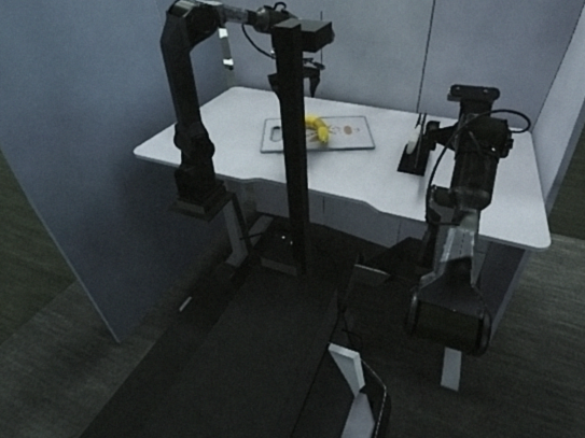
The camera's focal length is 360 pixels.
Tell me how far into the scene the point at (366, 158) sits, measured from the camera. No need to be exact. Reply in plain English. It's 107 cm away.
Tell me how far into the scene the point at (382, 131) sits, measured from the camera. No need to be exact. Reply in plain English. It's 118 cm away.
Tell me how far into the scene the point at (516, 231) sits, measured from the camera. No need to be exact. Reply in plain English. It's 80 cm away.
